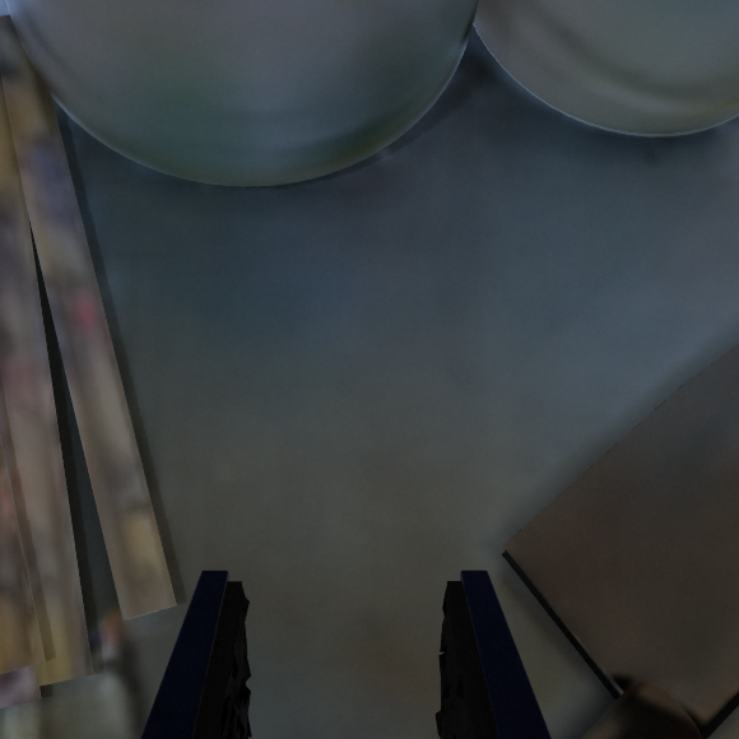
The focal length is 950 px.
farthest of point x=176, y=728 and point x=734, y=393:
point x=734, y=393
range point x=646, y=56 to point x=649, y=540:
17.3cm
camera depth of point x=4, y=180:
34.3cm
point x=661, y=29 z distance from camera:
33.2cm
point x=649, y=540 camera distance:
34.5cm
